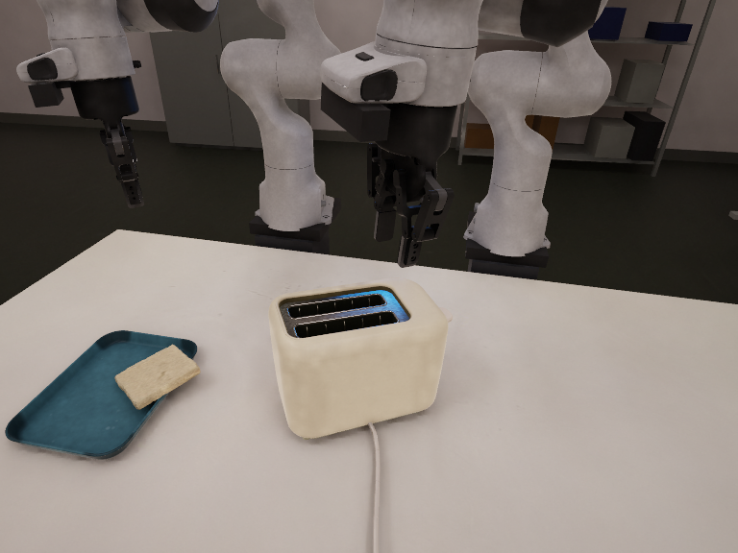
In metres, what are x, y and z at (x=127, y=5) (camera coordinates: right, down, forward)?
(-0.312, -0.350, 0.619)

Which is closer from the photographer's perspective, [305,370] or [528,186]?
[305,370]

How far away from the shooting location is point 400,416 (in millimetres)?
669

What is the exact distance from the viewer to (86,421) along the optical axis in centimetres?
65.0

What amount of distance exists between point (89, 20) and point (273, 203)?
0.537 m

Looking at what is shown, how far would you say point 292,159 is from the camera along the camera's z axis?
3.364ft

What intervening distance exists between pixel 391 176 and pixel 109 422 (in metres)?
0.507

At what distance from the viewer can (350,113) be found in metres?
0.399

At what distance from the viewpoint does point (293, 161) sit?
3.372 ft

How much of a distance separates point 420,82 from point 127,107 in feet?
1.455

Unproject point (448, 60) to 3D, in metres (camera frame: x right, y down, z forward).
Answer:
(0.064, -0.174, 0.388)

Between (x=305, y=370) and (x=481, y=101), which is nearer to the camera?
(x=305, y=370)

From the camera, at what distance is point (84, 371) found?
735mm

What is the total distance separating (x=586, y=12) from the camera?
1.319ft

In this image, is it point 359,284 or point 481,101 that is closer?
point 359,284

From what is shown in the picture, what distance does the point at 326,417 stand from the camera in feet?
1.984

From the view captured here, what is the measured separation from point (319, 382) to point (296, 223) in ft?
1.923
